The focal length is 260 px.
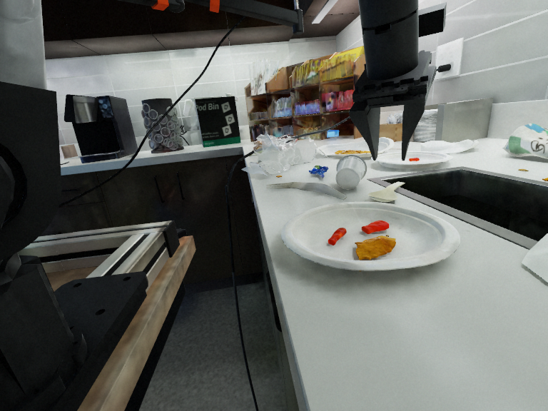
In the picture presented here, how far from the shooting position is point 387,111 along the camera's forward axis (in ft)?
4.39

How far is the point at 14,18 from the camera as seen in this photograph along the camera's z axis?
9.1 centimetres

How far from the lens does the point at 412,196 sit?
352mm

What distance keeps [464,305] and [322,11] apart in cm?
160.0

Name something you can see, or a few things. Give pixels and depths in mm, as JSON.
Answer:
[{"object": "crumpled clear plastic bag", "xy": [268, 154], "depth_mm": 629}, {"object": "small cup", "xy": [352, 175], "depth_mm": 405}, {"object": "spoon", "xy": [379, 195], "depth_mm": 362}, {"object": "coffee maker", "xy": [105, 118], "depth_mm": 1379}, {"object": "utensil", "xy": [322, 188], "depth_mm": 412}]

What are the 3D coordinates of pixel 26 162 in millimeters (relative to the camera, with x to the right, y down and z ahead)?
(-92, -16, 97)

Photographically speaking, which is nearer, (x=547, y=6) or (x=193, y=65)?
(x=547, y=6)

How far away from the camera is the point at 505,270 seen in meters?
0.19

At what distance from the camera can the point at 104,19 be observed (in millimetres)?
1353

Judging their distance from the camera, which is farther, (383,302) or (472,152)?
(472,152)

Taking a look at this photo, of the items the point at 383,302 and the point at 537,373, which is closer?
the point at 537,373

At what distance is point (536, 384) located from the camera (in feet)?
0.37

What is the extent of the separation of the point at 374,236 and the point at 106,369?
24.8 centimetres

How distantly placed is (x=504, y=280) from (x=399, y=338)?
0.318 feet

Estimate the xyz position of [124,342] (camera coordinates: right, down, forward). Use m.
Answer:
(-0.126, 0.115, 0.218)

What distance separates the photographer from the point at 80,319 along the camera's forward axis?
173 millimetres

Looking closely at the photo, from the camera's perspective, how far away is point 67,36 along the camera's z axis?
1352mm

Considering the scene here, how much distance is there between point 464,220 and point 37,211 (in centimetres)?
33.4
